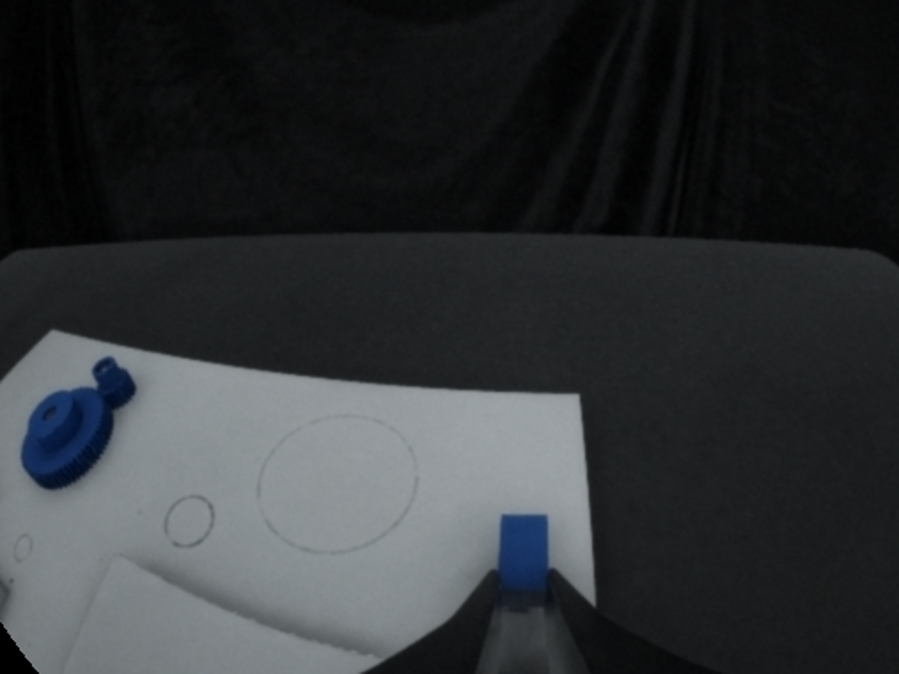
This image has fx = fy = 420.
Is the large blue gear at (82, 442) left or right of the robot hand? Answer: left
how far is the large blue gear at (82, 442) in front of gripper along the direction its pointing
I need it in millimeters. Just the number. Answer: 20
